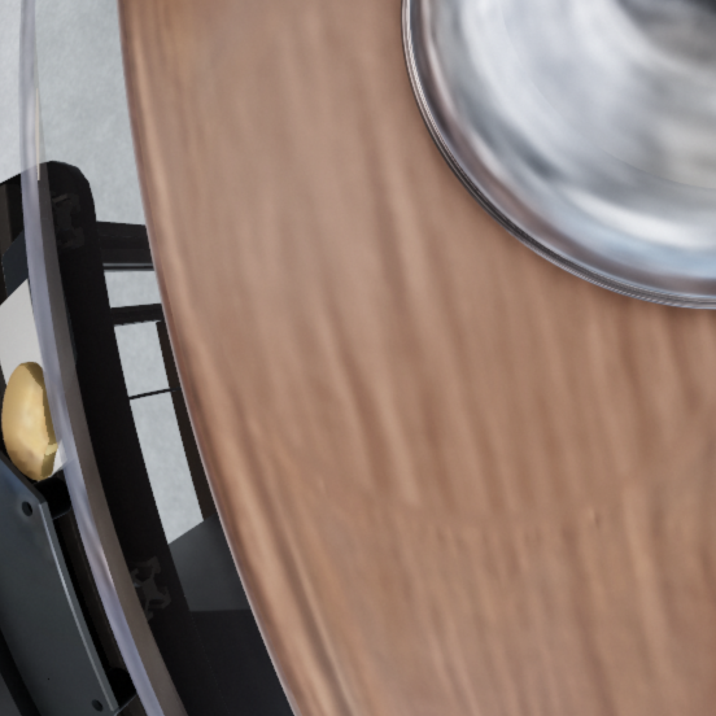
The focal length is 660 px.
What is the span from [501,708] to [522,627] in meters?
0.02

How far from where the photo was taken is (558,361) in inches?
3.72

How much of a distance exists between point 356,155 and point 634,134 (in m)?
0.04

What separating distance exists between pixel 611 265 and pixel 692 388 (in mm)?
23

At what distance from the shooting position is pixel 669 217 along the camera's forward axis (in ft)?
0.25

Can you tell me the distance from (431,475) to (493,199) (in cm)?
4.4

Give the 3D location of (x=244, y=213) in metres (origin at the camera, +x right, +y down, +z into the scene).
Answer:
(-0.019, -0.024, 0.108)

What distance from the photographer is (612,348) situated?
0.300 feet

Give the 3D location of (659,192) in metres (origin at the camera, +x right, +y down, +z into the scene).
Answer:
(0.039, -0.022, 0.077)

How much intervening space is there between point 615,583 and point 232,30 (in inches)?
4.49

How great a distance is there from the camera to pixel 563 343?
9.4 cm

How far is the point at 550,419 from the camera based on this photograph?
9.6 centimetres

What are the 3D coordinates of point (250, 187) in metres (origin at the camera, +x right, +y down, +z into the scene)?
(-0.018, -0.028, 0.107)

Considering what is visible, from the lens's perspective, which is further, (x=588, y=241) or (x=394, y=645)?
(x=394, y=645)

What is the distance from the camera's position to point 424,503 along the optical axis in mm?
104

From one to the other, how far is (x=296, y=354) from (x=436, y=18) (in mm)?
57

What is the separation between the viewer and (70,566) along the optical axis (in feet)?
0.69

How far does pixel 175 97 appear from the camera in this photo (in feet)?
0.36

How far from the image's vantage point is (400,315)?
0.332 ft
